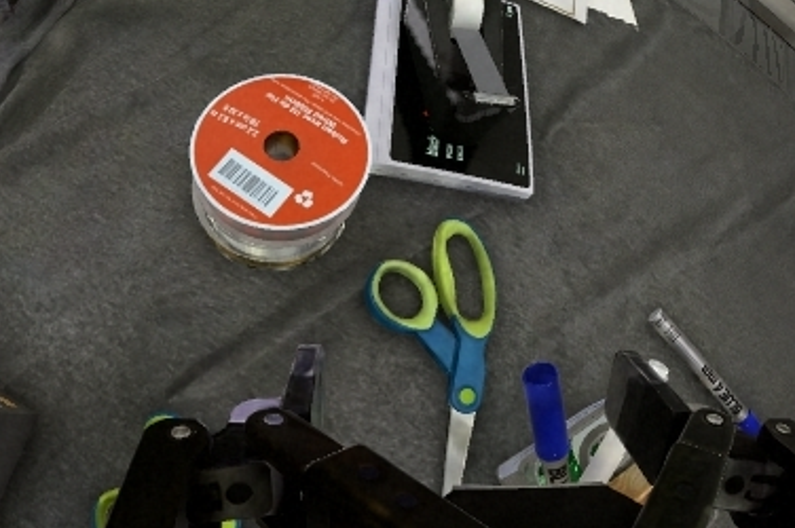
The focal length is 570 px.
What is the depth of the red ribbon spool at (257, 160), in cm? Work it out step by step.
True size ≈ 9.8 cm
Endpoints: (190, 160), (372, 160)
Apparent size = 372 - 190 = 182 px
Distance = focal length * true size / apparent size = 570 * 9.8 / 182 = 30.7 cm
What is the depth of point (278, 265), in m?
0.34
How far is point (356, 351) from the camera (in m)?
0.34
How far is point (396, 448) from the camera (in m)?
0.33
